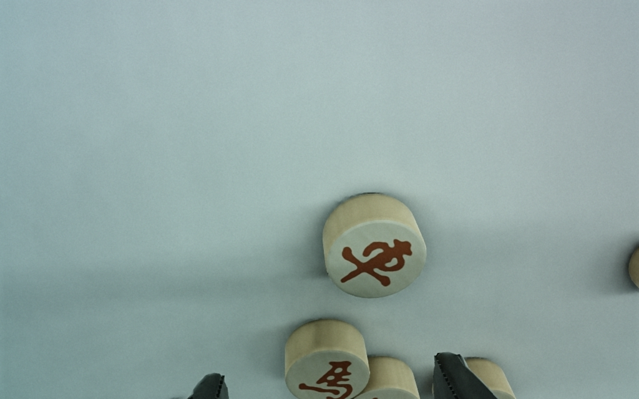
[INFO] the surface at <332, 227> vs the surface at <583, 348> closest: the surface at <332, 227>
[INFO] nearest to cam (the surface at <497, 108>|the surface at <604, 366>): the surface at <497, 108>
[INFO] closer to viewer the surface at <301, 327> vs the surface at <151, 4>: the surface at <151, 4>
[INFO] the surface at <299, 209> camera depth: 11.9 cm
